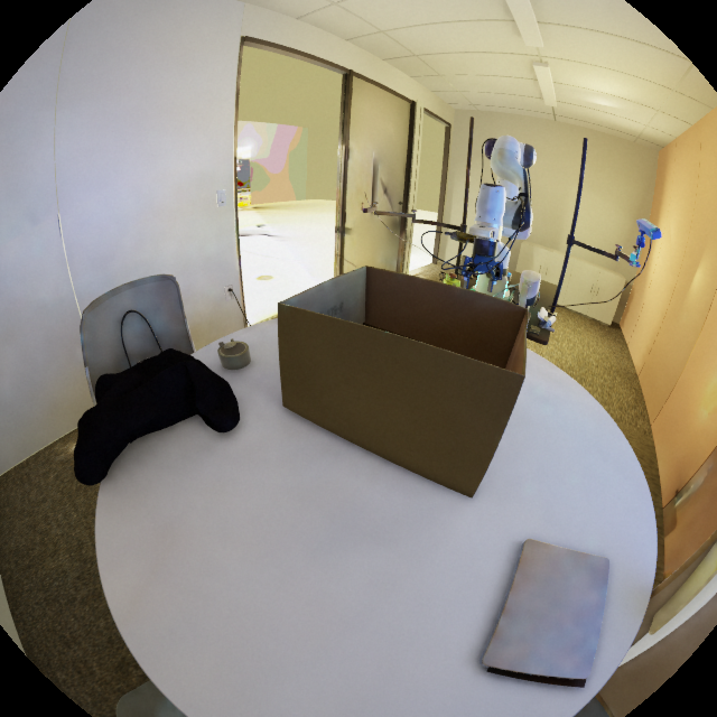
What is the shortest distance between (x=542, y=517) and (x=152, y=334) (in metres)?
1.237

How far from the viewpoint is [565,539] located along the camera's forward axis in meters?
0.418

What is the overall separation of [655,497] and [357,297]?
6.889ft

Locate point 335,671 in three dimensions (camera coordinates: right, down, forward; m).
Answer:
(-0.031, 0.418, 0.257)

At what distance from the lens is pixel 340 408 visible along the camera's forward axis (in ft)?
2.007

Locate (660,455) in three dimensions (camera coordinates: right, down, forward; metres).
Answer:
(2.103, 0.675, 1.324)

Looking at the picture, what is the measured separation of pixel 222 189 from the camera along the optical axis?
1712 mm

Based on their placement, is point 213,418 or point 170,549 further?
point 213,418

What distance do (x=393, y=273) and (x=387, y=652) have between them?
0.833 m

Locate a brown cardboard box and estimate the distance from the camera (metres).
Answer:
(408, 403), 0.525 metres

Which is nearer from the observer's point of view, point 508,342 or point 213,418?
point 213,418

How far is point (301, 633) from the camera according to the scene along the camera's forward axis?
0.304m

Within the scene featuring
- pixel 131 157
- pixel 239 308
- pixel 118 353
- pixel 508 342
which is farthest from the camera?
pixel 239 308

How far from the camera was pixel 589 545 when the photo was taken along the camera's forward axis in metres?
0.396

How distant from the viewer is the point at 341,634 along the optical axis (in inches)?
12.11

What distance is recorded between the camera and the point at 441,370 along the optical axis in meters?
0.471

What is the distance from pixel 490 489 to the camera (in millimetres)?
536

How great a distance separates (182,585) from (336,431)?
0.435m
